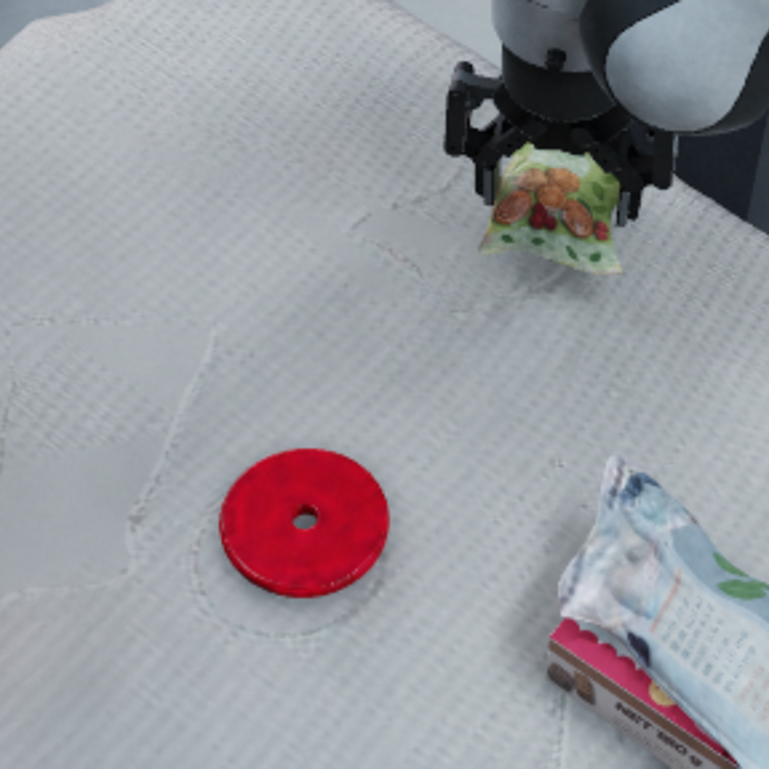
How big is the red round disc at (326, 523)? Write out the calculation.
True size ≈ 9.7 cm
Opposite edges: (218, 523), (389, 523)
Size in the image = 389 - 218 = 171 px
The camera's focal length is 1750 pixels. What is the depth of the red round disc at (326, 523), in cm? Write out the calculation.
Depth = focal length · true size / size in the image = 1750 · 9.7 / 171 = 99.3 cm
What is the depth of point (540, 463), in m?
1.051
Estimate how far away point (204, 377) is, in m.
1.070
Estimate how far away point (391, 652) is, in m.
0.972
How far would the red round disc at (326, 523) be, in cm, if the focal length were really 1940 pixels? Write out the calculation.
Depth = focal length · true size / size in the image = 1940 · 9.7 / 171 = 110.0 cm
